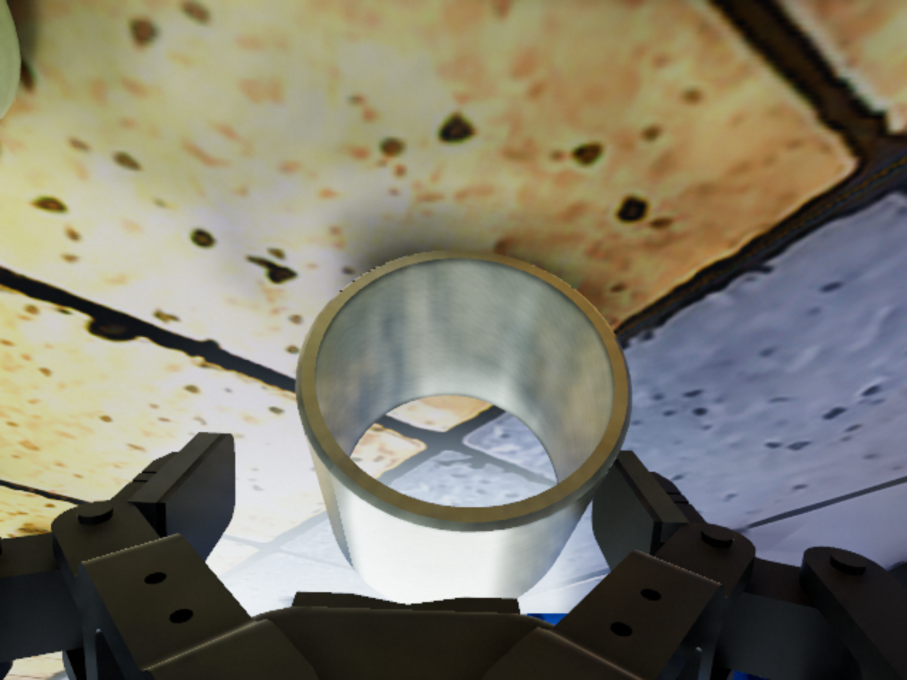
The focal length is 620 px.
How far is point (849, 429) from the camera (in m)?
0.210
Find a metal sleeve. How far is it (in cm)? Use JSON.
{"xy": [387, 344], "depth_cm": 16.3}
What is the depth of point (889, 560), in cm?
31.2
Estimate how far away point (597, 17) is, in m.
0.104
